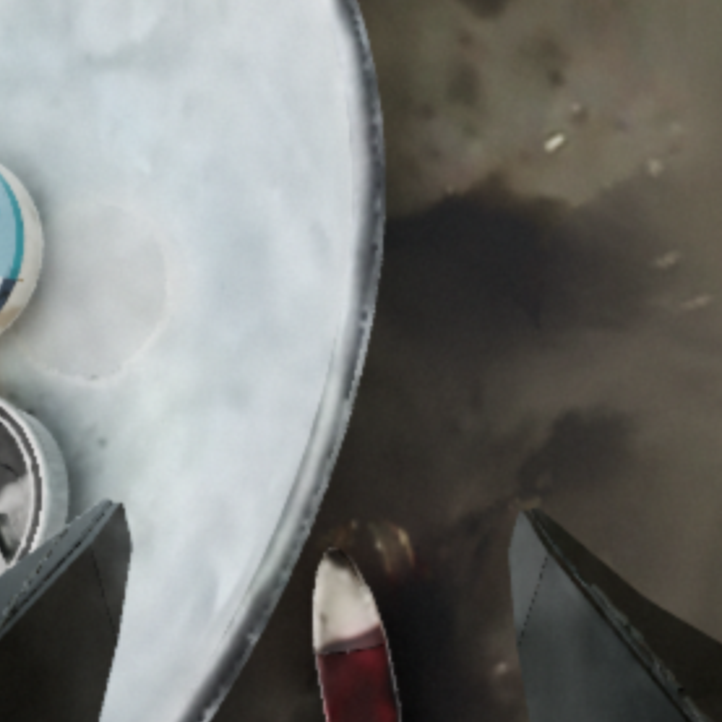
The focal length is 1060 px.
The paintbrush @ [347, 658] lies at roughly 24.6 cm from the camera.
Looking through the camera, point [626, 681] is about 10.0 cm away.
The range from the camera to point [160, 592] is 24.8 cm.
Point [387, 87] lies at roughly 28.8 cm from the camera.
From the lens, point [613, 97] is about 27.7 cm away.
The actual distance between point [626, 681] and the paintbrush @ [347, 658] is close to 15.3 cm.
